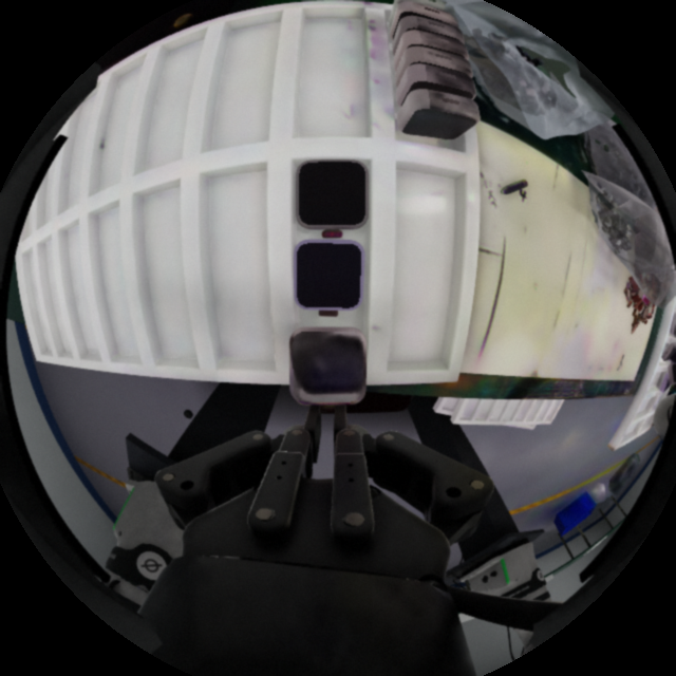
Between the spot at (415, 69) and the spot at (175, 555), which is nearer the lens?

The spot at (415, 69)

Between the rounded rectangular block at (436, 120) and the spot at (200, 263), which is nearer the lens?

The rounded rectangular block at (436, 120)

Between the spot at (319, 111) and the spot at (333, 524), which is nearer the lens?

The spot at (333, 524)

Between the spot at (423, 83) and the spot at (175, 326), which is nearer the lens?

The spot at (423, 83)

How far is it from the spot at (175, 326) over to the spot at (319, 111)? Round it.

Approx. 0.21 m

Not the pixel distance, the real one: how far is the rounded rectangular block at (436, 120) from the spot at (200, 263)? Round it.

Approx. 0.19 m

